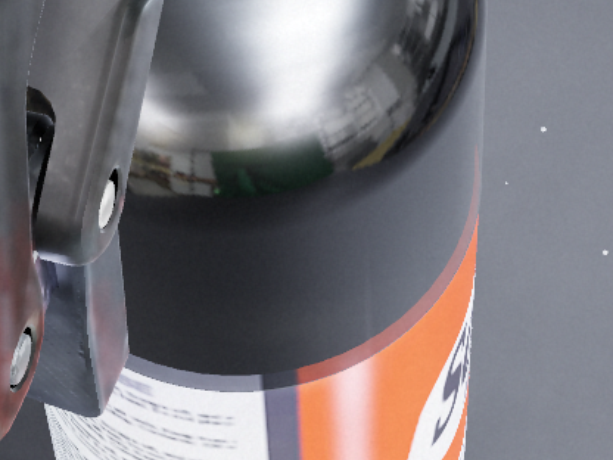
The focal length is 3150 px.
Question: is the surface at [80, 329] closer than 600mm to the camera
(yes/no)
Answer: yes

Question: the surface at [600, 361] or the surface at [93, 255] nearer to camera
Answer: surface at [93, 255]

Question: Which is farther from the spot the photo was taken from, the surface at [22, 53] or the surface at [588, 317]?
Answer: surface at [588, 317]

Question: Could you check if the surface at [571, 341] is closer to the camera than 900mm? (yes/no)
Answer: yes

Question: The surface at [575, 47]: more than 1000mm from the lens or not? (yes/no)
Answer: no

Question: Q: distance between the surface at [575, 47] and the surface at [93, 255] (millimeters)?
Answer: 264

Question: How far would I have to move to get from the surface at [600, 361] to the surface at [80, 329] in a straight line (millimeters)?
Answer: 214

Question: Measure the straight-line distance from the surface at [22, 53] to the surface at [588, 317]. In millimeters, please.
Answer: 279

